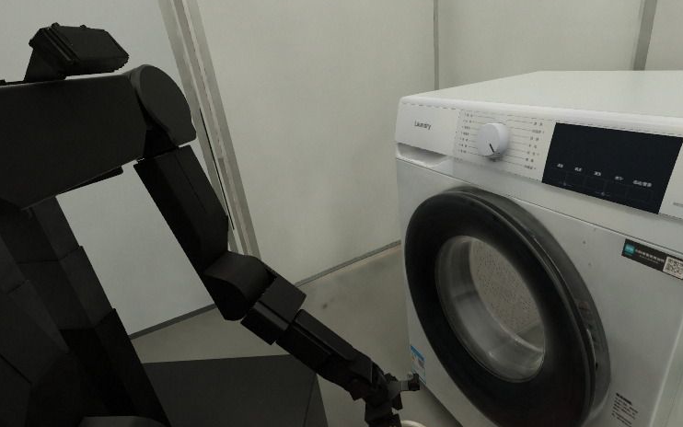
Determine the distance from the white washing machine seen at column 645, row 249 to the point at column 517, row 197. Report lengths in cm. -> 18.9 centimetres
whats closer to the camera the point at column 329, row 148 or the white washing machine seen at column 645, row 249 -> the white washing machine seen at column 645, row 249
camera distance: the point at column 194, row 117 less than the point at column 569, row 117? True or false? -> false
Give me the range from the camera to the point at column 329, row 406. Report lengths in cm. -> 111.1 centimetres
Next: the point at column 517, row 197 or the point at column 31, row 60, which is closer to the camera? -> the point at column 31, row 60
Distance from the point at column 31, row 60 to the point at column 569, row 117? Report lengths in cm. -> 62.8 centimetres
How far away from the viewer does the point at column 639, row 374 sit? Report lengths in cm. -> 44.3 centimetres
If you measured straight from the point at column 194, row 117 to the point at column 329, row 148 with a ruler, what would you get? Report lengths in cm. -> 47.8 centimetres
